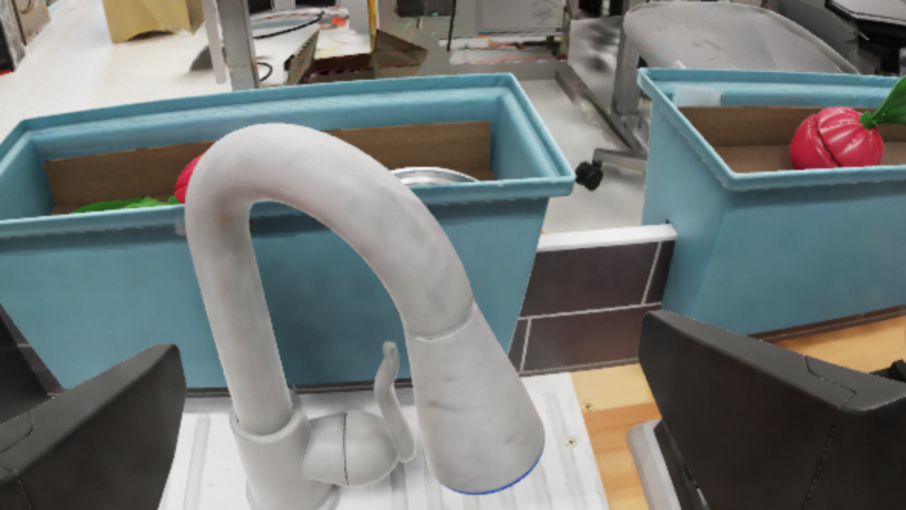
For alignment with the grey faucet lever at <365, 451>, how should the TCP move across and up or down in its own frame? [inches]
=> Left: 0.3 in; down: 4.5 in.
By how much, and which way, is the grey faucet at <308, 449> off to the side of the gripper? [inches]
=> Left: 1.3 in.
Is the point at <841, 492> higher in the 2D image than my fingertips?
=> No.
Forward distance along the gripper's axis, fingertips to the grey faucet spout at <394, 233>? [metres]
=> ~0.035 m.
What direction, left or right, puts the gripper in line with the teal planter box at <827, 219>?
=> Right.
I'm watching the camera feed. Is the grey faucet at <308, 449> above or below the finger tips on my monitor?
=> Below.
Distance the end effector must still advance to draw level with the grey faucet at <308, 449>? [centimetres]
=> ~12.5 cm.
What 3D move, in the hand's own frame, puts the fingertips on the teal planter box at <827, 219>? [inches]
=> Right: 8.4 in; down: 0.5 in; forward: 5.1 in.
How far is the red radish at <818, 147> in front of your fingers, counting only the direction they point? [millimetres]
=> ~153 mm.
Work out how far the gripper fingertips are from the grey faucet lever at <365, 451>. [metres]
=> ~0.167 m.
